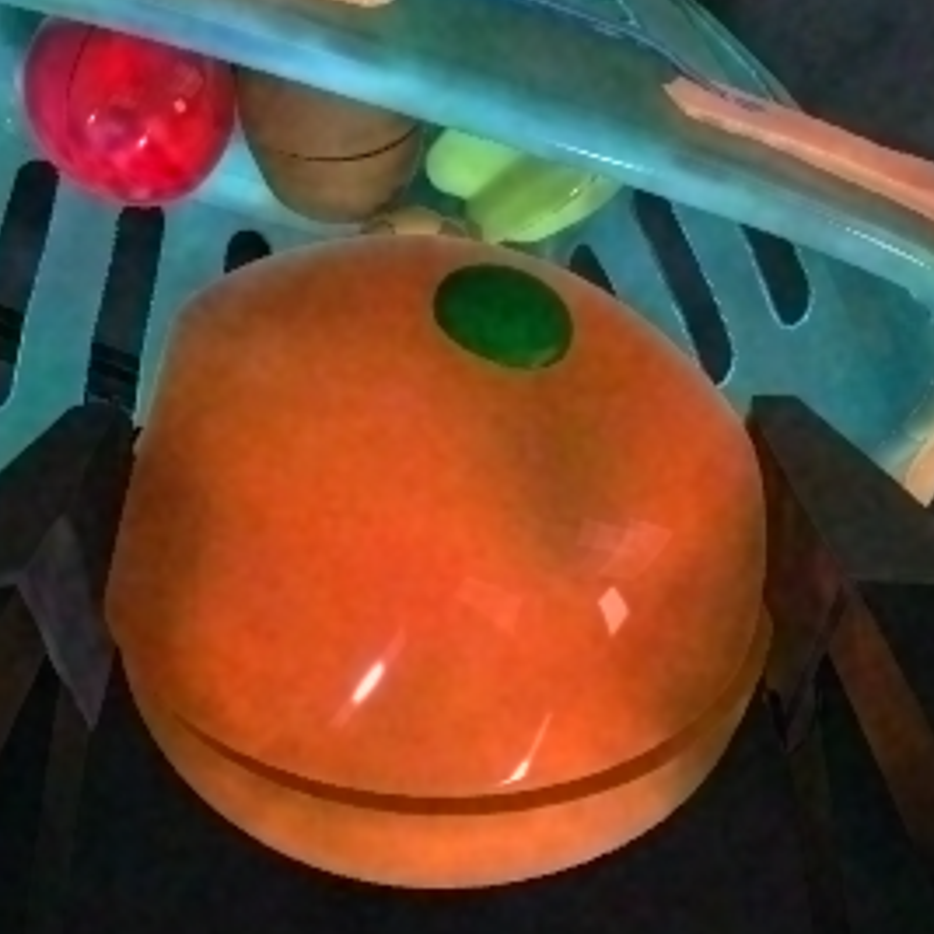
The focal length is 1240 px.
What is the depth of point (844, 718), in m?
0.098
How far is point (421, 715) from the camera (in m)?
0.082
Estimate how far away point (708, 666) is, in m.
0.093
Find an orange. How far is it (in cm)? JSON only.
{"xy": [313, 529], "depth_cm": 8.3}
